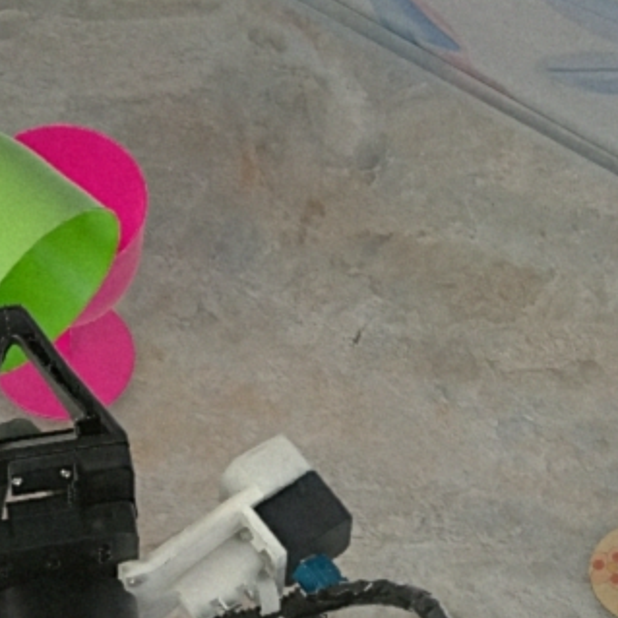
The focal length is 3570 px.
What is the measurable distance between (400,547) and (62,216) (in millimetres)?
504

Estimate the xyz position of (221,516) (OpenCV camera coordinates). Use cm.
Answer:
(-3.3, 7.8, 133.6)

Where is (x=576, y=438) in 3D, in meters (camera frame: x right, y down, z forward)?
(0.140, 0.068, 1.872)

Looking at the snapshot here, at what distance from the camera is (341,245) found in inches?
75.56

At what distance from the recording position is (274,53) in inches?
77.75

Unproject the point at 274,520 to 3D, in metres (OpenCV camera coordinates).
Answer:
(-0.013, 0.079, 1.342)

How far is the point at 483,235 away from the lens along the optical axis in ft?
6.32

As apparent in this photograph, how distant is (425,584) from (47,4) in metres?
0.40

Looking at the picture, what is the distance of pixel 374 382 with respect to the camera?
1881mm

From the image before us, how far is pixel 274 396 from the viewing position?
187.4cm

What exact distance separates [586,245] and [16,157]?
1.942ft

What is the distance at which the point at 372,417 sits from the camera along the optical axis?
187.1 centimetres

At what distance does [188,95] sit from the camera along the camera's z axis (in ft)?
6.42

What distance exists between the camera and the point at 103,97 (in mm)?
1955

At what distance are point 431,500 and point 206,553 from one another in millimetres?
515

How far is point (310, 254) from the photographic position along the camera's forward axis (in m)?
1.92
